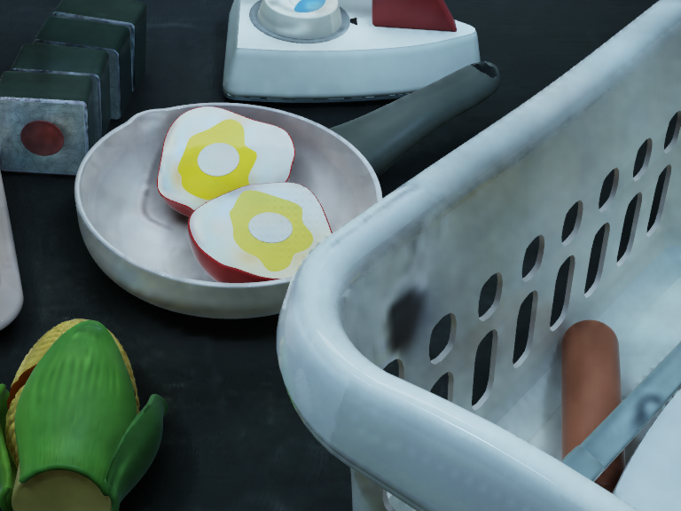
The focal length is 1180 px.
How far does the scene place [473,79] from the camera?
51.2 cm

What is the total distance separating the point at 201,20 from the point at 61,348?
0.288m

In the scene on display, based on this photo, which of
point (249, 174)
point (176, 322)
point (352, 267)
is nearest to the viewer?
point (352, 267)

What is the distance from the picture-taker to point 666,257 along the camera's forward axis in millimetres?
479

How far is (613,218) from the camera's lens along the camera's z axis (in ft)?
1.386

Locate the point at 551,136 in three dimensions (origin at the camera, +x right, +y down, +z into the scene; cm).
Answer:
(6.2, -3.5, 35.1)

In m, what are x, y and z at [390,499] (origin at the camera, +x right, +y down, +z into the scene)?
(0.015, 0.073, 0.354)

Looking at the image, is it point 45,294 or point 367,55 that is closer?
point 45,294

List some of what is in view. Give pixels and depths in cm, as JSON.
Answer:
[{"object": "toy corn cob", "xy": [88, 421], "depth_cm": 34.0}]

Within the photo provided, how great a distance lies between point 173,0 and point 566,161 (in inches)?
12.32

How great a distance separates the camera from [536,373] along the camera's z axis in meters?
0.415

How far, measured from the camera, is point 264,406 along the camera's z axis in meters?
0.406

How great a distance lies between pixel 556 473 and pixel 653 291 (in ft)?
0.796

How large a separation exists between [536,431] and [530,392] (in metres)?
0.015

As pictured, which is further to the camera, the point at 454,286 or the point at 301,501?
the point at 301,501

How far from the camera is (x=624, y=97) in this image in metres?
0.388

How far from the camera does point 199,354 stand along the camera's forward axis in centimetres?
42.3

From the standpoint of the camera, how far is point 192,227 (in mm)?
433
